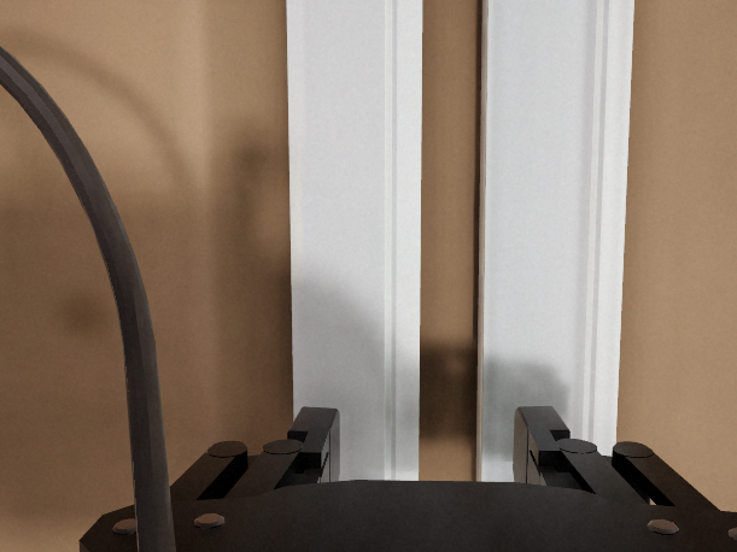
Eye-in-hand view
**Question:** Looking at the image, is the spot at pixel (509,121) situated on the gripper's left or right?
**Answer:** Right.

**Question:** Fingertips to the spot at pixel (616,341), what's the distance?
**Answer:** Roughly 4.9 cm.

**Question:** Say how far the tool tip is from the spot at pixel (495,94).
**Answer:** Roughly 8.0 cm.

**Question:** up or down in the cam view to aim at the spot at pixel (509,121)
**Answer:** Up.

**Question:** In the direction the fingers point, how far is the spot at pixel (509,121) ahead of the jaws?
**Answer:** Roughly 1.6 cm.

